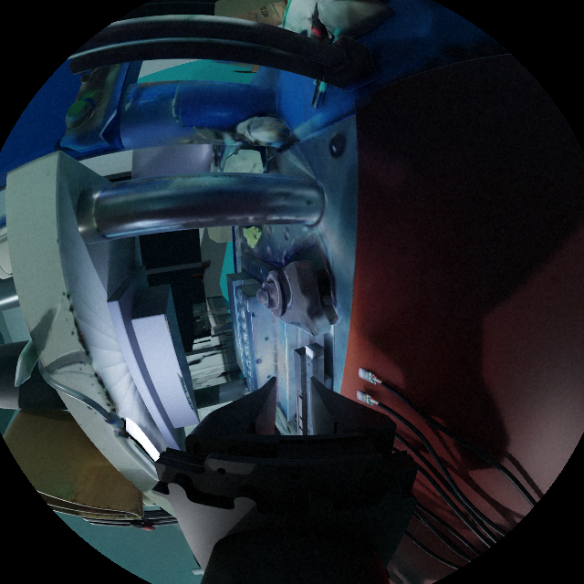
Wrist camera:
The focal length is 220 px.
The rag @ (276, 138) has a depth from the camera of 20 centimetres.
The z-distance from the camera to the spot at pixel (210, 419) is 7 centimetres.
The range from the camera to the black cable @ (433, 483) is 8 centimetres.
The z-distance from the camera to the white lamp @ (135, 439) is 10 centimetres.
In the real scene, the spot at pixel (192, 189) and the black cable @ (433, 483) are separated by 24 centimetres, point to point.
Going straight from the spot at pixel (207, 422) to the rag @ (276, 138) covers 25 centimetres.
